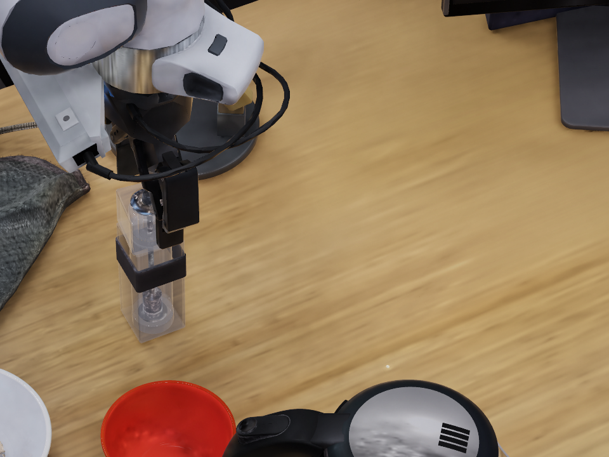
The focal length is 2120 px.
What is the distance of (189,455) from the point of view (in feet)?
5.81

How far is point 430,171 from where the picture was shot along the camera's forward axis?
79.10 inches

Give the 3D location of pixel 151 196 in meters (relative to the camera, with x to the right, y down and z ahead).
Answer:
(-0.123, -0.026, 1.702)

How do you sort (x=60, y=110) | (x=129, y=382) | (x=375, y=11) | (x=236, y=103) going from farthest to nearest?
(x=375, y=11) > (x=236, y=103) > (x=129, y=382) > (x=60, y=110)

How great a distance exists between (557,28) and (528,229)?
0.28 m

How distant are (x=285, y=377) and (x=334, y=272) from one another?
0.427ft

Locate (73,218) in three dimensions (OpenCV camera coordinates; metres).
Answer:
(-0.213, -0.009, 1.954)

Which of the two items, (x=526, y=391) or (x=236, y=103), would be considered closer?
(x=526, y=391)

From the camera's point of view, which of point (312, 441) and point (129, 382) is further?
point (129, 382)

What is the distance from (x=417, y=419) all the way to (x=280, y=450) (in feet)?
0.33

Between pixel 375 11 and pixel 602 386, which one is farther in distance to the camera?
pixel 375 11

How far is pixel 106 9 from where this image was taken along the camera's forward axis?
1.50m

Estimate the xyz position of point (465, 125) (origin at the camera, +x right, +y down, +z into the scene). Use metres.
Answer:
(0.156, -0.099, 2.052)

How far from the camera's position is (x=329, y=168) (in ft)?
6.59

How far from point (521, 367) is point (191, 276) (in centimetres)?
30.6

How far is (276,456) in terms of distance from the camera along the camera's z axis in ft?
4.98

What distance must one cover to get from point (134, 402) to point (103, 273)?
18.7 cm

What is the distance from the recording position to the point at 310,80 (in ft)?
6.85

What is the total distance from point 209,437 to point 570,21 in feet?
2.11

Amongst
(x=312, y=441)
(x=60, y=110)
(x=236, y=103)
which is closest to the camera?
(x=312, y=441)

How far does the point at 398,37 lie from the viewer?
213.6 centimetres

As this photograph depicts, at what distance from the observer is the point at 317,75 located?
2.09 metres

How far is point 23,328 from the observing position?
6.113ft
